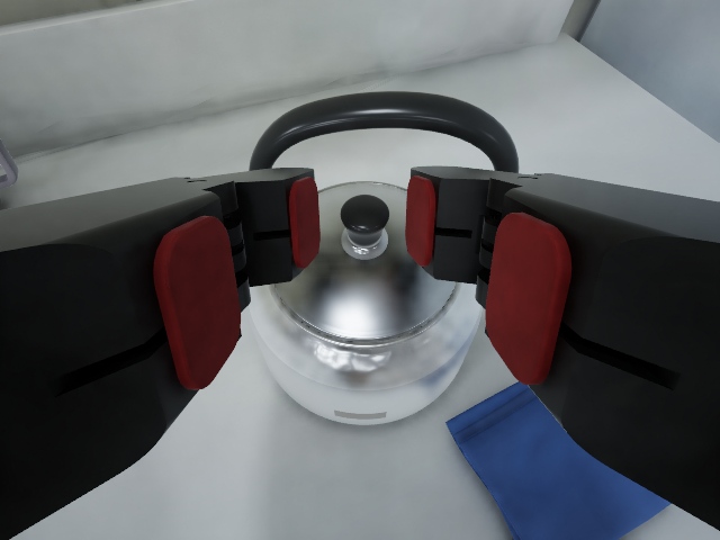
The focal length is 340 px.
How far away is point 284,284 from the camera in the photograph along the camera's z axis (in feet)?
0.611

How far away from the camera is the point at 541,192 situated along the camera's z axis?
0.078 meters

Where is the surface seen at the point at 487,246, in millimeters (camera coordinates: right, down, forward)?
(42, -8, 113)

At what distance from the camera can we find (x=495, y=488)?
209mm

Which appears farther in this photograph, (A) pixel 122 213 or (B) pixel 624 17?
(B) pixel 624 17

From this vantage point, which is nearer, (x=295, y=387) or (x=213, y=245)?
(x=213, y=245)

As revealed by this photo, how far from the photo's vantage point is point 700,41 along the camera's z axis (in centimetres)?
39.9

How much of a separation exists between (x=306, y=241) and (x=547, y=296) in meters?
0.094

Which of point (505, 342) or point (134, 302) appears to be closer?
point (134, 302)

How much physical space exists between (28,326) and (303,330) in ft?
0.436

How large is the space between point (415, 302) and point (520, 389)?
0.130m

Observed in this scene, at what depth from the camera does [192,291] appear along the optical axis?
0.219ft

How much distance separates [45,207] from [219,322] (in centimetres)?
4.0

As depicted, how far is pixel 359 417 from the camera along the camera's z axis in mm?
214

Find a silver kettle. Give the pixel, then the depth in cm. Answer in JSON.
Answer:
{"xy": [300, 356], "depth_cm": 18.1}

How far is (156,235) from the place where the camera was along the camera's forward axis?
2.36 inches

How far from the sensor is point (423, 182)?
0.128 meters

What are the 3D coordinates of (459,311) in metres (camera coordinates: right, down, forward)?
(0.055, 0.023, 0.189)
